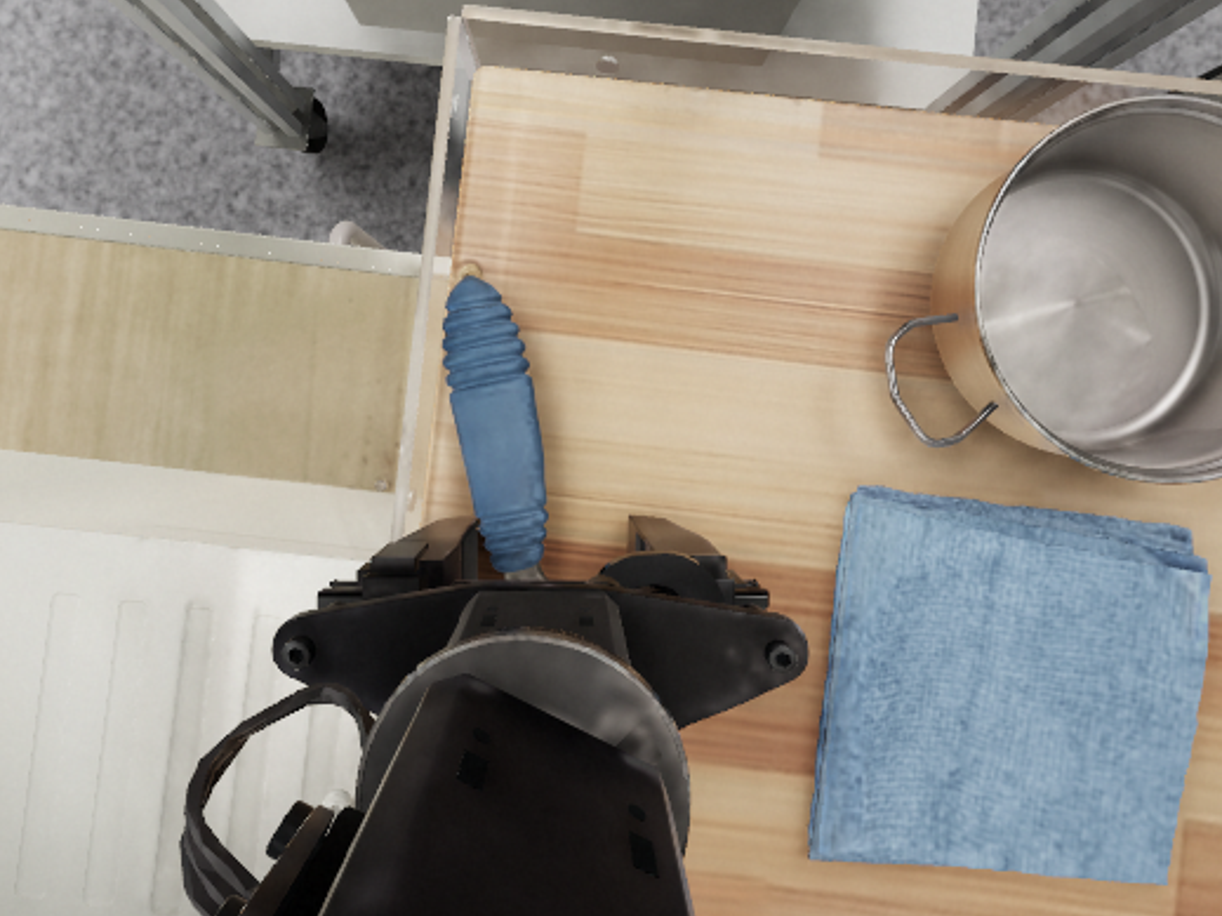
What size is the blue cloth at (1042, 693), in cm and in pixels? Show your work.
Physical span ≈ 10.5 cm
Opposite edges: (829, 670), (1195, 711)
Apparent span = √((1195 − 829)² + (711 − 670)²) = 368 px
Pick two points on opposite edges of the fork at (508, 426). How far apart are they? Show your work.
Physical span ≈ 2.3 cm
Opposite edges: (457, 437), (539, 420)
Apparent span = √((539 − 457)² + (437 − 420)²) = 84 px
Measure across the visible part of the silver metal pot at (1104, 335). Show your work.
Physical span ≈ 9.4 cm
Opposite edges: (1104, 104), (1104, 472)
Apparent span = 472 − 104 = 368 px
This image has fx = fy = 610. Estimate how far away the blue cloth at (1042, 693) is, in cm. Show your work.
Depth = focal length × physical span ÷ apparent span = 610 × 10.5 ÷ 368 = 17.4 cm
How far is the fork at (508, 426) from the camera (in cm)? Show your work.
Depth = focal length × physical span ÷ apparent span = 610 × 2.3 ÷ 84 = 16.7 cm
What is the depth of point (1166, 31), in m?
0.340
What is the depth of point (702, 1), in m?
0.446
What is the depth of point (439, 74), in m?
0.719
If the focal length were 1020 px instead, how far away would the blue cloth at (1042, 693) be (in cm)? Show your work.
Depth = focal length × physical span ÷ apparent span = 1020 × 10.5 ÷ 368 = 29.1 cm
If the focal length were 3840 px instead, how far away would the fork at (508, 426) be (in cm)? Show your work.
Depth = focal length × physical span ÷ apparent span = 3840 × 2.3 ÷ 84 = 105.1 cm
